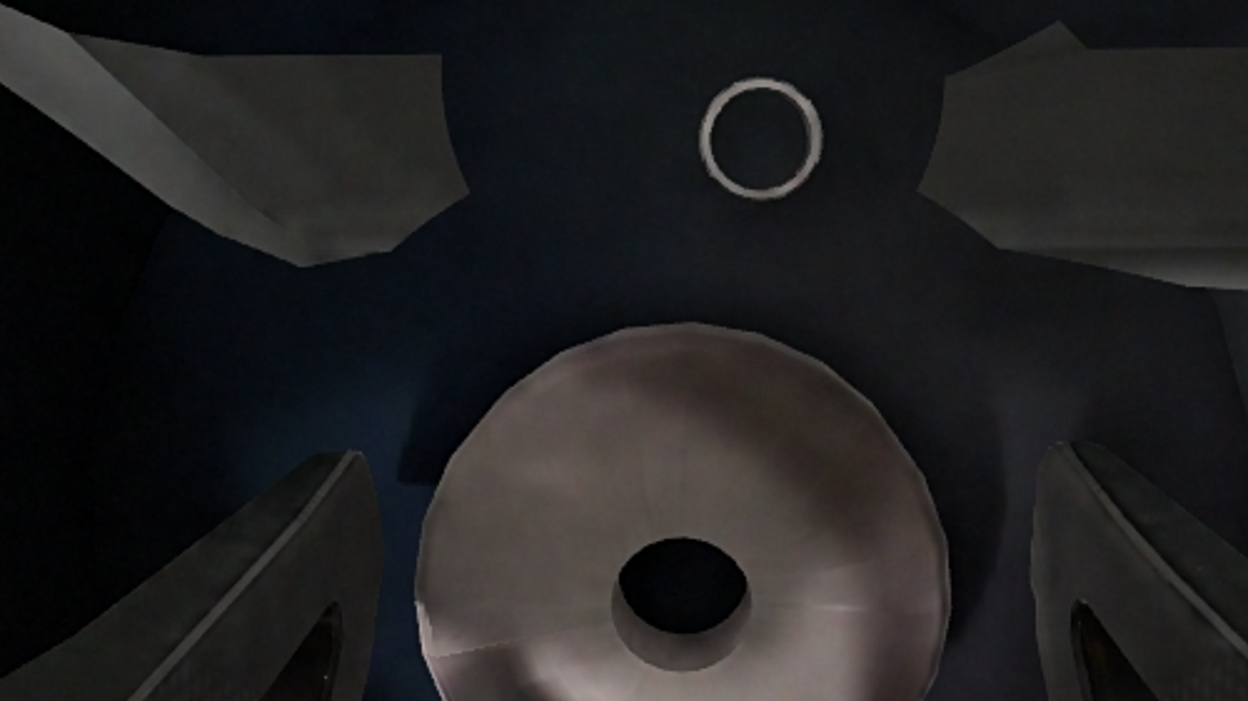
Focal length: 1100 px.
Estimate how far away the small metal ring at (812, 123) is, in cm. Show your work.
True size ≈ 1.2 cm
Opposite edges: (760, 77), (760, 202)
Apparent size = 202 - 77 = 125 px
Distance from the camera = focal length * true size / apparent size = 1100 * 1.2 / 125 = 10.6 cm
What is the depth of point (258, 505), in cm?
9.3
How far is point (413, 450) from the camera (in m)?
0.117
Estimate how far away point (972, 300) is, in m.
0.114
